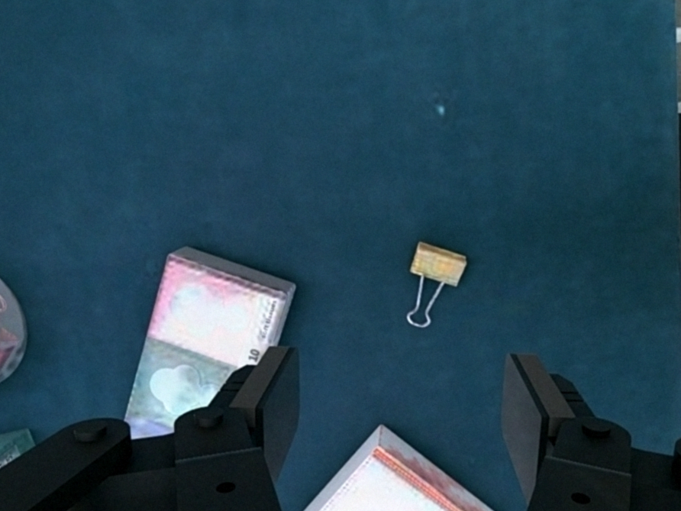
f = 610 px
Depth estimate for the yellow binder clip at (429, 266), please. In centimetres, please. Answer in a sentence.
The yellow binder clip at (429, 266) has a depth from the camera of 38.9 cm.
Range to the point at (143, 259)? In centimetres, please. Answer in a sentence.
Measured from the camera, the point at (143, 259) is 42.1 cm away.
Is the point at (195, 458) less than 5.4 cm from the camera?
nope
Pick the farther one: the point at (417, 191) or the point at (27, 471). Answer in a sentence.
Of the two, the point at (417, 191) and the point at (27, 471), the farther is the point at (417, 191).
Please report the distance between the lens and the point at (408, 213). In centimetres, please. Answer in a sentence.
Judging by eye, the point at (408, 213) is 39.4 cm from the camera.
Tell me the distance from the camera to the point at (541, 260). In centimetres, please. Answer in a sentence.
The point at (541, 260) appears at a camera distance of 38.9 cm.
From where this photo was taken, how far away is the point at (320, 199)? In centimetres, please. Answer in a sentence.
The distance between the lens and the point at (320, 199) is 39.9 cm.
